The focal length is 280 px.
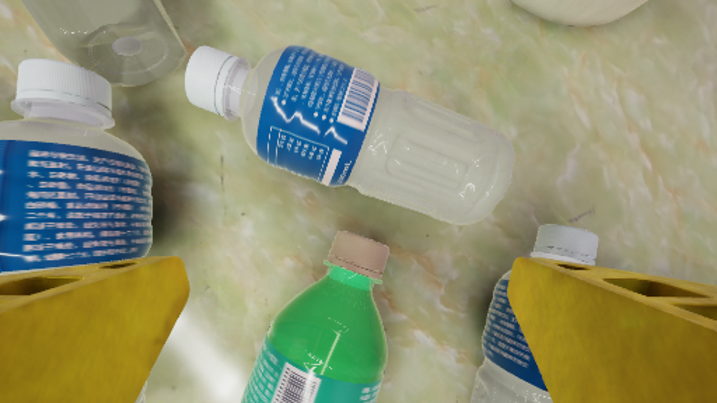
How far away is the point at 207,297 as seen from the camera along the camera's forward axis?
0.532 ft

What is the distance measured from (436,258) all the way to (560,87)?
177 mm

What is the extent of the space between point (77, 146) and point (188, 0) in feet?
0.417

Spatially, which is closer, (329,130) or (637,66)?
(329,130)

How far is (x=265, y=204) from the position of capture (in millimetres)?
174

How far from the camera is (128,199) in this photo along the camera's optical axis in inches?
4.86

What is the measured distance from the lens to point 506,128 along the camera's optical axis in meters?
0.213

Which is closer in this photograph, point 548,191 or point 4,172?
point 4,172

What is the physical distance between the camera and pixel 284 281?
17.1 cm

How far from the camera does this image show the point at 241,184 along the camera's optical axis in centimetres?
17.3

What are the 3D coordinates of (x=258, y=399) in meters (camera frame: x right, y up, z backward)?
(-0.042, -0.083, -0.116)

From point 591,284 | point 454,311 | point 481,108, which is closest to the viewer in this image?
point 591,284

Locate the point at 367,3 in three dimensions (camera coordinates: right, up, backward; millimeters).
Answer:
(7, 144, -203)

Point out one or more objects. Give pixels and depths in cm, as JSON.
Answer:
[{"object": "clear plastic bottle", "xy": [332, 142], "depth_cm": 12.6}, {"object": "green plastic bottle", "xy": [349, 346], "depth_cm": 11.7}]

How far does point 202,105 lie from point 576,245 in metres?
0.217

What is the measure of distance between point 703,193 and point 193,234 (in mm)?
408

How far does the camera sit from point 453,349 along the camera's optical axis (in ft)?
0.611

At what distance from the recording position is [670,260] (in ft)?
0.751
